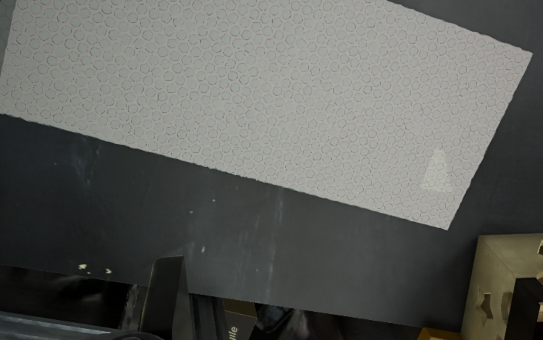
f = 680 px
Of the spot at pixel (27, 201) and the spot at pixel (435, 281), the shallower in depth is the spot at pixel (27, 201).
Measured from the camera, the spot at pixel (167, 250) is 72.6cm away.
Measured from the camera, the spot at pixel (112, 313) sits behind the spot at pixel (429, 317) by 77.8cm.
Relative to the camera, the spot at pixel (285, 224) sits at a depth of 73.7cm.
From where the picture was taken, the spot at pixel (132, 160) is about 68.0cm away.
